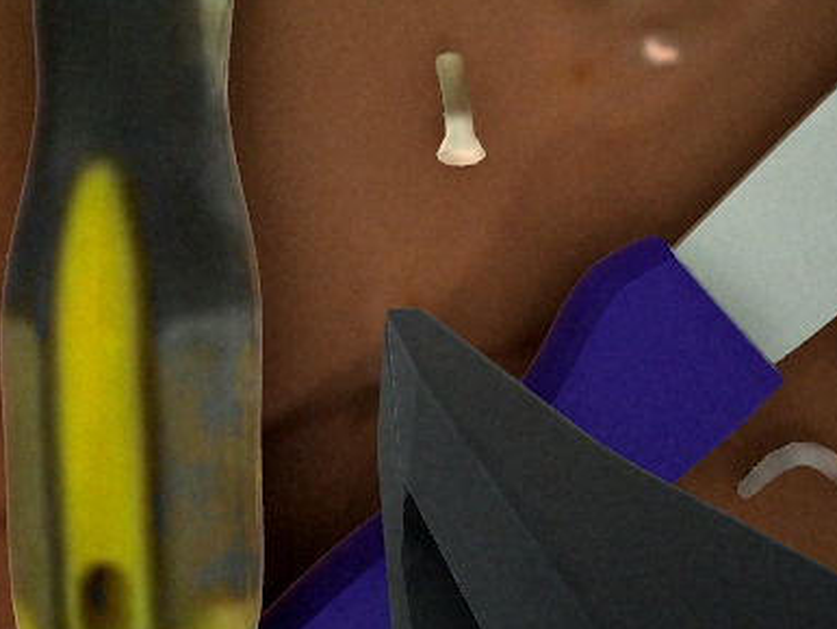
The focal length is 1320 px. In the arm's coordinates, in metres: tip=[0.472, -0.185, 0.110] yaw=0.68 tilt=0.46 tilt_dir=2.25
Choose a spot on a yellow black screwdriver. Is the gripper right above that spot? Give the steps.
Yellow black screwdriver: at (81, 415)
Going straight down, the gripper lands at: (105, 353)
Error right in the picture ≈ -0.002 m
Error up in the picture ≈ -0.006 m
Picture right, in the arm's axes = (cos(yaw), sin(yaw)) = (cos(0.68), sin(0.68)) = (0.778, 0.629)
Picture up, in the arm's axes = (-sin(yaw), cos(yaw)) = (-0.629, 0.778)
Move = error right × picture right + error up × picture up = -0.002 × (0.778, 0.629) + (-0.006) × (-0.629, 0.778) = (0.002, -0.006) m
New position = tip + move = (0.472, -0.185) + (0.002, -0.006) = (0.474, -0.191) m
Length of the move = √(0.002² + (-0.006)²) = 0.006 m
Lined up (within 0.02 m)? 0.006 < 0.02, so yes
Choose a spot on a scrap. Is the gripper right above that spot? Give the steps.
Scrap: at (757, 471)
Going straight down, the gripper lands at: (105, 353)
Error right in the picture ≈ 0.072 m
Error up in the picture ≈ -0.018 m
Picture right, in the arm's axes = (cos(yaw), sin(yaw)) = (cos(0.68), sin(0.68)) = (0.778, 0.629)
Picture up, in the arm's axes = (-sin(yaw), cos(yaw)) = (-0.629, 0.778)
Move = error right × picture right + error up × picture up = 0.072 × (0.778, 0.629) + (-0.018) × (-0.629, 0.778) = (0.067, 0.031) m
New position = tip + move = (0.472, -0.185) + (0.067, 0.031) = (0.539, -0.154) m
Length of the move = √(0.067² + 0.031²) = 0.074 m
Lined up (within 0.02 m)? 0.074 ≥ 0.02, so no
